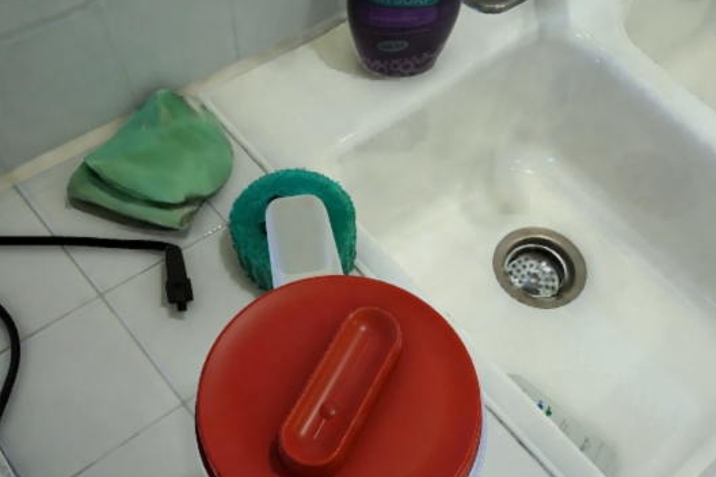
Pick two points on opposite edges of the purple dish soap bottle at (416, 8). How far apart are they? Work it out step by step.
Actual size ≈ 10.0 cm
Opposite edges: (345, 8), (461, 8)
Apparent size = 461 - 345 = 116 px
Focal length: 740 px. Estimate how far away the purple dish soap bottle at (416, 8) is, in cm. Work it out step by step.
Depth = focal length · actual size / apparent size = 740 · 10.0 / 116 = 63.8 cm
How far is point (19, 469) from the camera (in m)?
0.490
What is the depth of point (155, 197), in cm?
56.6
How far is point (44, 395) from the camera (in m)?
0.515
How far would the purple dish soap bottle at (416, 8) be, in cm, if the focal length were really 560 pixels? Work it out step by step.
Depth = focal length · actual size / apparent size = 560 · 10.0 / 116 = 48.3 cm
